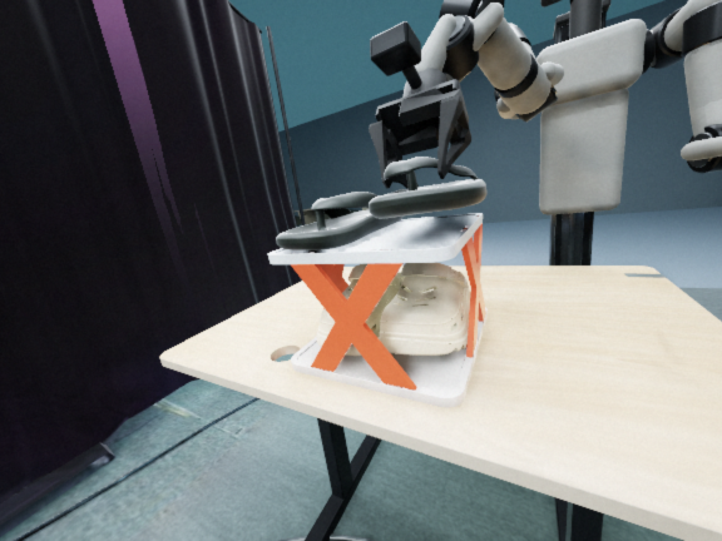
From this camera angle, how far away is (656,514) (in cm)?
21.1

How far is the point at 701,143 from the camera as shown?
59.2 centimetres

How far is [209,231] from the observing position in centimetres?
147.2

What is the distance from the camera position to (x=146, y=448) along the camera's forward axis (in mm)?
1110

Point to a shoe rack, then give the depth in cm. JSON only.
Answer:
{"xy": [436, 243], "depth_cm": 30.5}

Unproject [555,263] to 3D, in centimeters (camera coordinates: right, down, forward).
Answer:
(61.2, -2.2, 99.0)

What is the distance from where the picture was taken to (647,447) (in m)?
0.257

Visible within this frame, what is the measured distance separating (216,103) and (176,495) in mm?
1780

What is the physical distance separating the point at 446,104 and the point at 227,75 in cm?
181.2

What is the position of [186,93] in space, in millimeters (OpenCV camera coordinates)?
(-856, -857, 1354)

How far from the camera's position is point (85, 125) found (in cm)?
112.6

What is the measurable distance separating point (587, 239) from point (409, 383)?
891 mm

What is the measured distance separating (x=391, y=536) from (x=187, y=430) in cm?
92.3

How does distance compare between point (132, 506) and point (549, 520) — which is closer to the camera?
point (549, 520)

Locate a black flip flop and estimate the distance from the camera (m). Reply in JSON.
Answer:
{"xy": [464, 194], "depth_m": 0.275}

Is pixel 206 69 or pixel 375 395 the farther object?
pixel 206 69

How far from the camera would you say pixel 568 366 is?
1.203 feet

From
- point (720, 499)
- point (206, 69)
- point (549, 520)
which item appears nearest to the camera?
point (720, 499)

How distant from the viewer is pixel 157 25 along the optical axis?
1.242 metres
